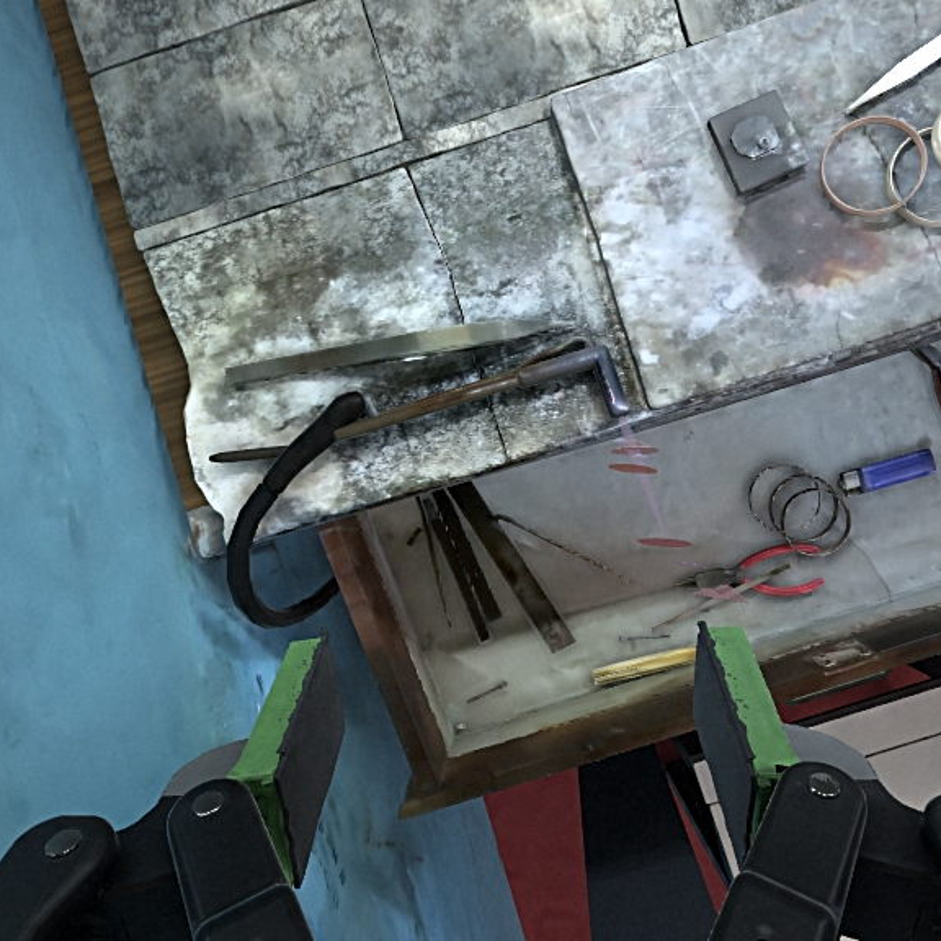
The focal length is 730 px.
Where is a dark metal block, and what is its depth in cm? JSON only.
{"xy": [762, 133], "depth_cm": 46.3}
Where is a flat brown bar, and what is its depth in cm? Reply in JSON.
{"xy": [553, 636], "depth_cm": 68.8}
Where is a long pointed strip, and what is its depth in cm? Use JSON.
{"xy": [923, 56], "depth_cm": 46.1}
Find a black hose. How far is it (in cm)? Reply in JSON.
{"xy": [249, 597], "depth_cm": 50.6}
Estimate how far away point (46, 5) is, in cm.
54.7
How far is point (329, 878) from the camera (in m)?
0.610
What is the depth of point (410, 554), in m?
0.691
